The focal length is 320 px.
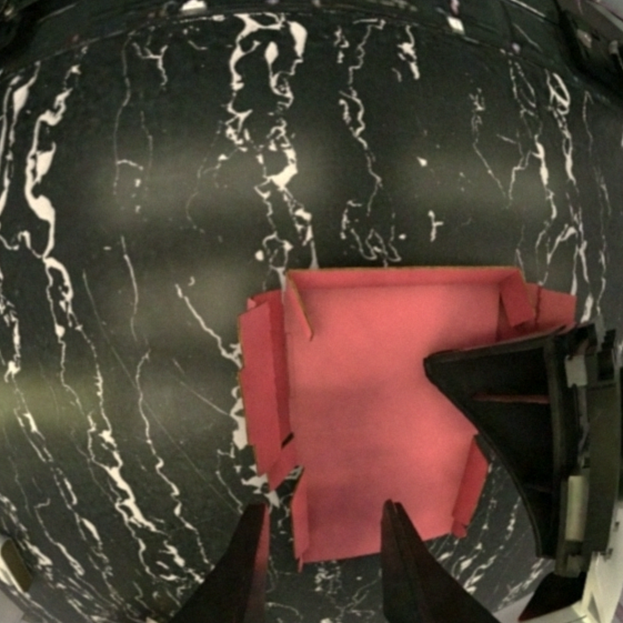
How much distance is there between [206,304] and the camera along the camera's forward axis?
0.150m

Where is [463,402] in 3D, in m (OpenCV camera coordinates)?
(0.076, 0.046, 0.143)

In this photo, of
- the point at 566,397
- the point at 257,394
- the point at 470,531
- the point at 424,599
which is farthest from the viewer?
the point at 470,531

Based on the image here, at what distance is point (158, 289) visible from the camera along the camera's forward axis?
0.477 ft

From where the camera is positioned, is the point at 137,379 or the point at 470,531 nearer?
the point at 137,379

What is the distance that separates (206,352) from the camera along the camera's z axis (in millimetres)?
154

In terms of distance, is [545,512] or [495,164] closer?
[545,512]

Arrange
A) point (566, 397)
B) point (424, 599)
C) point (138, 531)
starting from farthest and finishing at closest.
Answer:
1. point (138, 531)
2. point (566, 397)
3. point (424, 599)

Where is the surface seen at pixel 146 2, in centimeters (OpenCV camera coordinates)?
(-10.1, -19.0, 11.0)

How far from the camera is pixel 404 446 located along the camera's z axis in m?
0.178

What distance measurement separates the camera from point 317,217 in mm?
148

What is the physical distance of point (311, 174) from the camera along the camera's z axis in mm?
144

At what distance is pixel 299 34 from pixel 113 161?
0.393 feet

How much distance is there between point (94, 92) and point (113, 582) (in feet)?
1.296

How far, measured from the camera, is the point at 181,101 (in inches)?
5.04

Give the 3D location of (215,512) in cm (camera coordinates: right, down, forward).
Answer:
(-6.3, 13.3, 17.5)

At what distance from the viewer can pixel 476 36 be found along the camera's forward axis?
138 mm

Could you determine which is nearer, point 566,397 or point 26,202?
point 566,397

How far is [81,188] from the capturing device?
12.9cm

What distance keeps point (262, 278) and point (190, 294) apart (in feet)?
0.120

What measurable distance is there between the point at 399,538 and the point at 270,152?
0.168 m

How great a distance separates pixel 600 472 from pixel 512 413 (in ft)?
0.188

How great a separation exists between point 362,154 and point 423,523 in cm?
25.5
